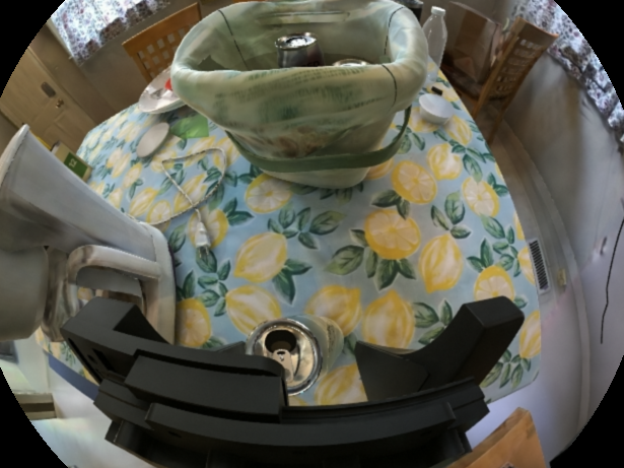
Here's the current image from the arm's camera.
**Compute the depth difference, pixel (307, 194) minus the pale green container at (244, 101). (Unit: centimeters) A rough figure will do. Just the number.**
18

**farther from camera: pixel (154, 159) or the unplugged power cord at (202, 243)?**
pixel (154, 159)

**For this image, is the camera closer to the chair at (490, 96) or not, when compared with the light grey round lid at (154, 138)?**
Nope.

